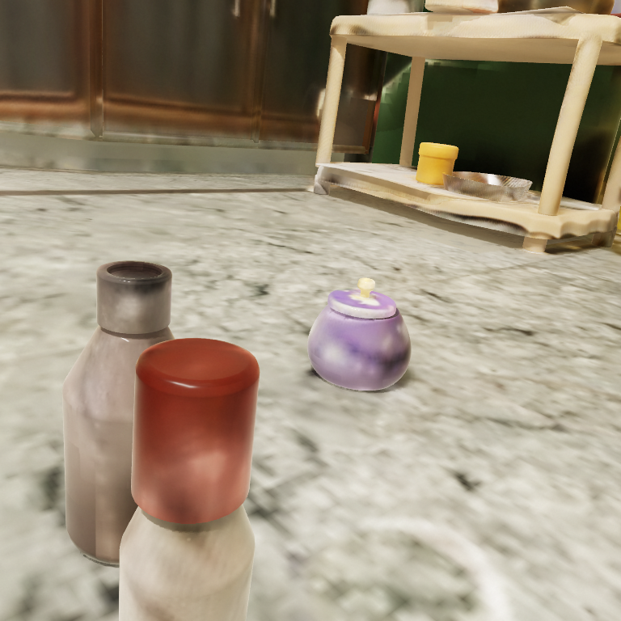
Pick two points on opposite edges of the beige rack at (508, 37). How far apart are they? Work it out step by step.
Actual size ~ 41.2 cm
Edge pixels: (467, 12), (467, 223)
Size in pixels = 223 - 12 = 211 px
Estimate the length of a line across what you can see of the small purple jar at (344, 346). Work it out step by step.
Actual size ~ 9.1 cm
Edge pixels: (307, 345), (411, 350)
Size in pixels = sqrt((411 - 307)**2 + (350 - 345)**2) = 104 px
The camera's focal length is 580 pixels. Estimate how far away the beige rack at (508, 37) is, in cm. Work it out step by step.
Depth = focal length * actual size / size in pixels = 580 * 41.2 / 211 = 113.3 cm
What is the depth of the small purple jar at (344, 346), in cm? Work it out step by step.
Depth = focal length * actual size / size in pixels = 580 * 9.1 / 104 = 50.8 cm
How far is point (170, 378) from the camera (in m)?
0.159
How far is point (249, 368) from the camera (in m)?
0.171
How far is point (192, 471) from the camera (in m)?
0.166
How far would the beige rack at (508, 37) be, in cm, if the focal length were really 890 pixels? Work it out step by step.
Depth = focal length * actual size / size in pixels = 890 * 41.2 / 211 = 173.8 cm
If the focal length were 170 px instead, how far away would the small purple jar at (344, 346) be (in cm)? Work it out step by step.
Depth = focal length * actual size / size in pixels = 170 * 9.1 / 104 = 14.9 cm
